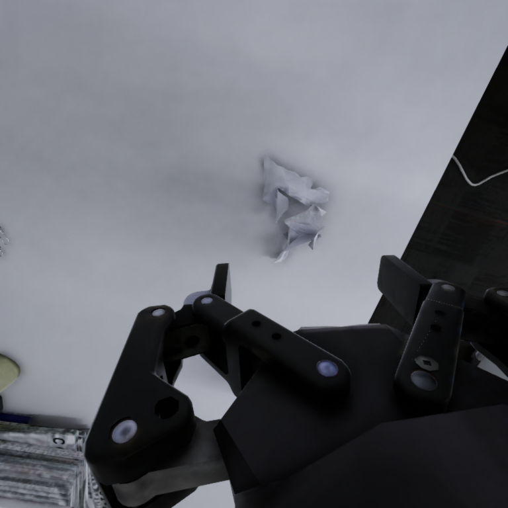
The forward distance from the fingertips along the gripper's axis to the crumpled white paper at (304, 192) is 0.10 m.
The crumpled white paper at (304, 192) lies to the gripper's right.
The sideways and vertical offset from the gripper's axis to the stacked magazine at (63, 476) is 0.26 m to the left and 0.32 m down.
For the jaws to point directly at the crumpled white paper at (304, 192), the camera frame direction is up.
Ignoring sideways offset, the stacked magazine at (63, 476) is ahead of the fingertips along the gripper's axis by 0.06 m.
